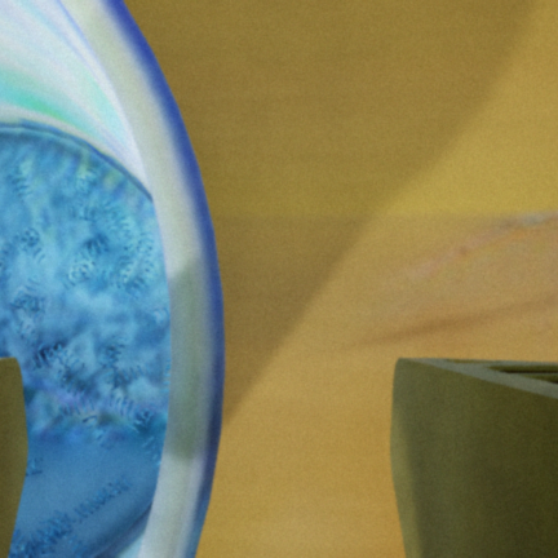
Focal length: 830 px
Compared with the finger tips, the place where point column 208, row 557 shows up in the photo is lower.
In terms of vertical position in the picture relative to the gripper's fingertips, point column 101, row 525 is further down.
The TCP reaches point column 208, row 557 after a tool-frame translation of 0.003 m left, 0.094 m down and 0.089 m forward.
